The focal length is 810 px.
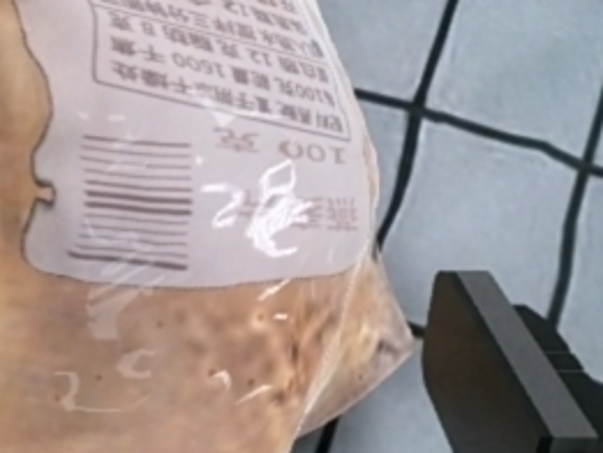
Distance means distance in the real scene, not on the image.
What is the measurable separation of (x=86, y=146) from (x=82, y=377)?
0.115ft

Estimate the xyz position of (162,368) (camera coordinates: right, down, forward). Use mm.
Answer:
(-20, 20, 117)

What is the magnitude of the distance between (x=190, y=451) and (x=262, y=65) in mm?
61

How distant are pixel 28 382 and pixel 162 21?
0.204 ft

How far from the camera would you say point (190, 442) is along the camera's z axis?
11.8 centimetres

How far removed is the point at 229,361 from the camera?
0.380 feet

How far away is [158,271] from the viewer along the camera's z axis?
11.7 cm

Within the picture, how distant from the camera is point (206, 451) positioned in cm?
11.8

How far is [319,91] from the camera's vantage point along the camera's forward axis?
0.443 ft

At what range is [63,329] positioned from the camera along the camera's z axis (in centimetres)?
12.1

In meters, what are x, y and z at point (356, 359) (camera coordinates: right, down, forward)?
(0.010, 0.025, 0.159)

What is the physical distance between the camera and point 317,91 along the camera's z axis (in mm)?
135

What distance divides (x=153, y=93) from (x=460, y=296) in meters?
0.054

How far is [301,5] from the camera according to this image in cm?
15.6

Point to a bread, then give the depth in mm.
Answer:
(197, 116), 122 mm
